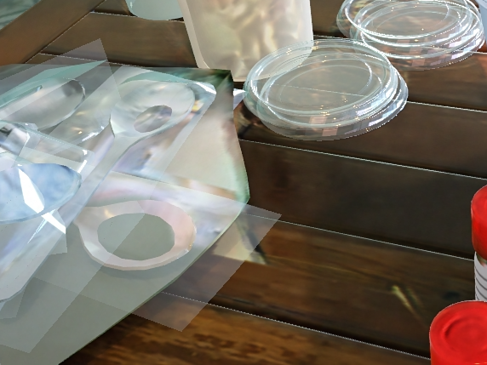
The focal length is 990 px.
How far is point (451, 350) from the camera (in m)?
0.273
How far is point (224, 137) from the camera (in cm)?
45.3
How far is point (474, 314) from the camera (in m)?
0.283
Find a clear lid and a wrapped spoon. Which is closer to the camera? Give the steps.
Clear lid: at (429, 8), depth ~ 51.7 cm
Wrapped spoon: at (156, 253), depth ~ 38.1 cm
Comparison: 38.1 < 51.7
Answer: wrapped spoon
